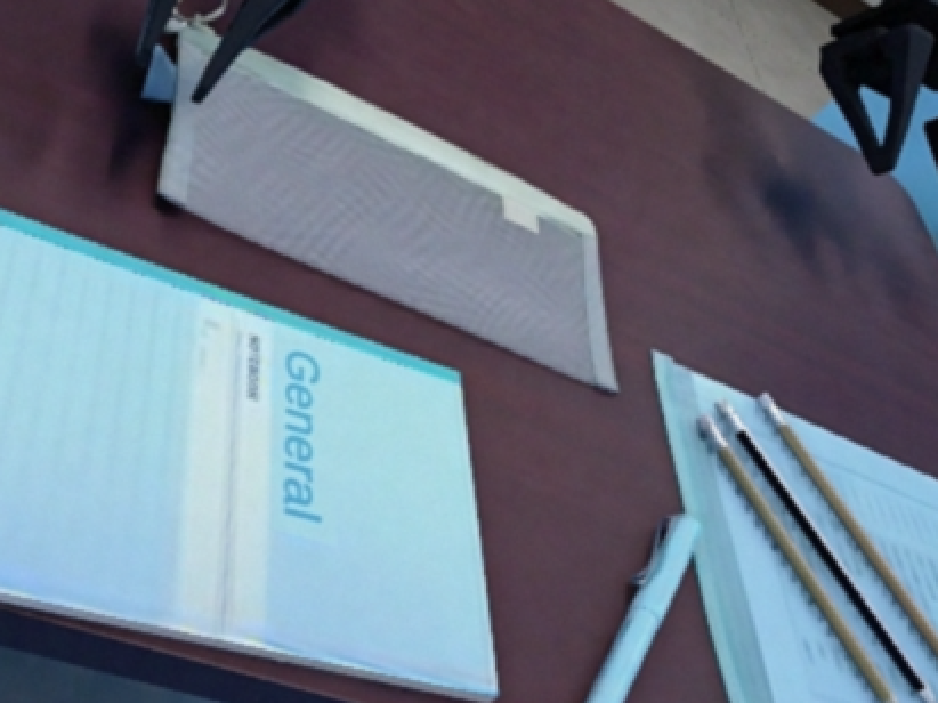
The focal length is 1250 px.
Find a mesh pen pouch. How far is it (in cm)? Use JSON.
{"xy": [526, 259], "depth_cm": 58.2}
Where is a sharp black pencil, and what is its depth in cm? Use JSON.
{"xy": [882, 628], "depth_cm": 55.2}
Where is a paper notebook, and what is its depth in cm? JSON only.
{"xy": [58, 469], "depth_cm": 36.2}
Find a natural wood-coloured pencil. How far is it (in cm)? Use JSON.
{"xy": [777, 423], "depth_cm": 61.8}
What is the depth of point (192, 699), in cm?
118.8
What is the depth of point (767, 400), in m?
0.622
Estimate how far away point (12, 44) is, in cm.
47.7
